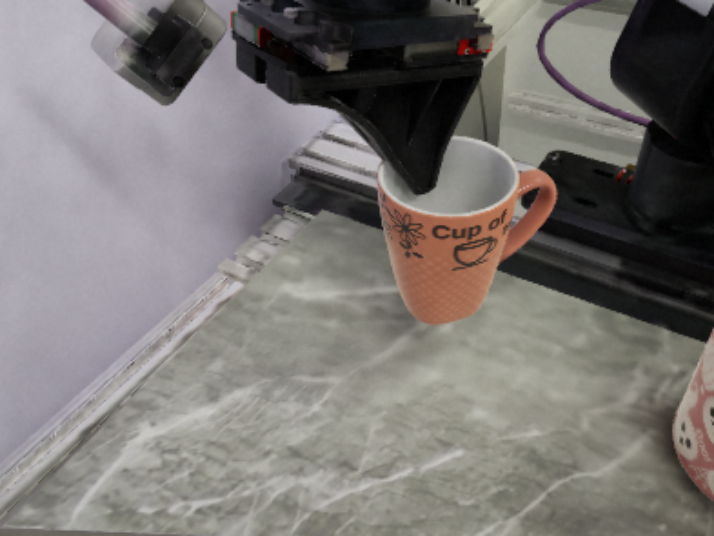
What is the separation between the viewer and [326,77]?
0.879ft

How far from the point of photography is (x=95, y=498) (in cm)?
35.3

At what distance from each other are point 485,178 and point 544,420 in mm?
137

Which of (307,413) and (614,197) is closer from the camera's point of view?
(307,413)

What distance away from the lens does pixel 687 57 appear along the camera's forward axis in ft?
1.130

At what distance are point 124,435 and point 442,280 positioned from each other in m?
0.198

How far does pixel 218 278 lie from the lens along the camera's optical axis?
489mm

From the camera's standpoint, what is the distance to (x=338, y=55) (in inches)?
9.75

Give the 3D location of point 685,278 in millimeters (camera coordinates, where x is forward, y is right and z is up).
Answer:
(441, 219, -7)

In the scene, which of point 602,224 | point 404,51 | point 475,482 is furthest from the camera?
point 602,224

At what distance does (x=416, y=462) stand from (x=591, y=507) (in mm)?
90

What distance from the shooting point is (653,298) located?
44.6 cm

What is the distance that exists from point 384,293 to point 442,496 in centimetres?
14.9

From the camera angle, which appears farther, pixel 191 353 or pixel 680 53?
pixel 191 353

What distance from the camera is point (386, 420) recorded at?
0.377m

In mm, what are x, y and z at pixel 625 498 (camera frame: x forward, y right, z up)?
(335, 135, -116)

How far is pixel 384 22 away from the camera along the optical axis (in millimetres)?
258
